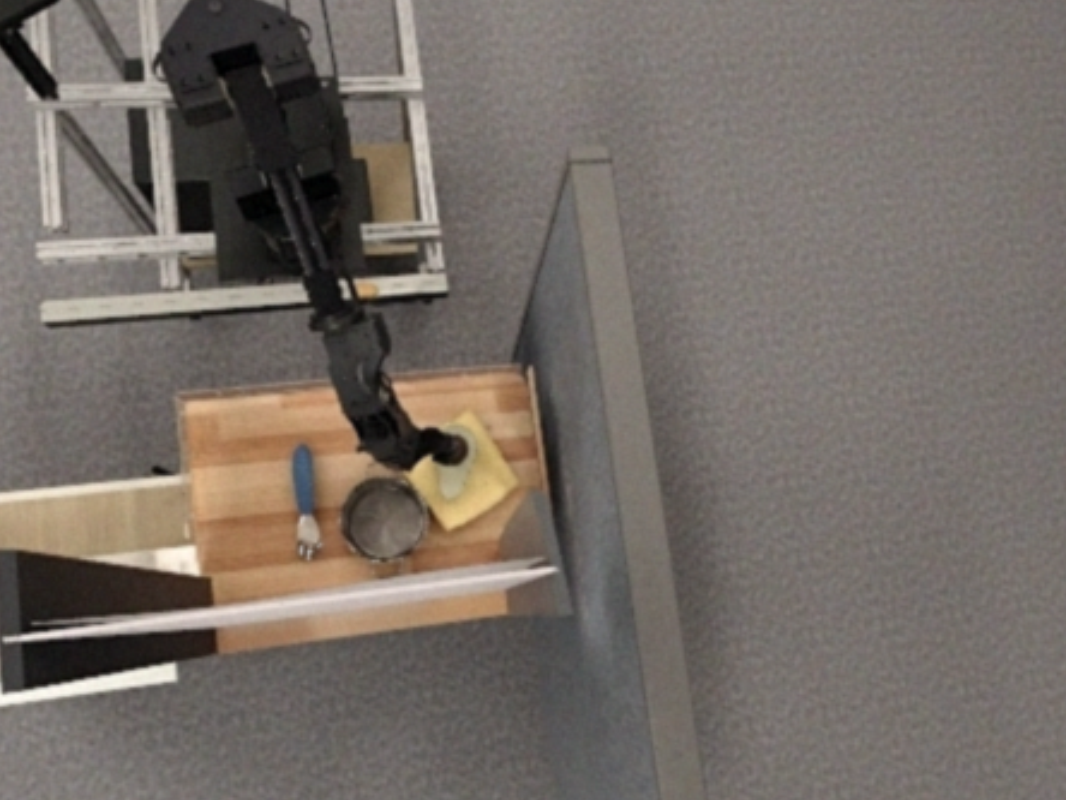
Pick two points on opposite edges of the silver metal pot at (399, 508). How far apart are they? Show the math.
True span ~ 10.0 cm
Edges: (360, 554), (407, 483)
Span in the image = sqrt((407 - 360)**2 + (554 - 483)**2) = 85 px
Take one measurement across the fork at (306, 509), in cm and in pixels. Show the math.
True span ~ 12.1 cm
Edges: (302, 444), (309, 549)
Span in the image = sqrt((309 - 302)**2 + (549 - 444)**2) = 105 px
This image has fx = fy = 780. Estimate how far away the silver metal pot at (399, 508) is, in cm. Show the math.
Depth = focal length * true span / span in the image = 780 * 10.0 / 85 = 91.8 cm
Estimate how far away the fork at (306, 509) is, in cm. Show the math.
Depth = focal length * true span / span in the image = 780 * 12.1 / 105 = 89.9 cm
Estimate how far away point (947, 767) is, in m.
1.605
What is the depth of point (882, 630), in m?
1.622
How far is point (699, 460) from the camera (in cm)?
161.1
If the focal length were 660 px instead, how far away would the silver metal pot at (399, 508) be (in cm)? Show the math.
Depth = focal length * true span / span in the image = 660 * 10.0 / 85 = 77.6 cm
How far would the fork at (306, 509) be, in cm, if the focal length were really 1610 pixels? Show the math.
Depth = focal length * true span / span in the image = 1610 * 12.1 / 105 = 185.5 cm
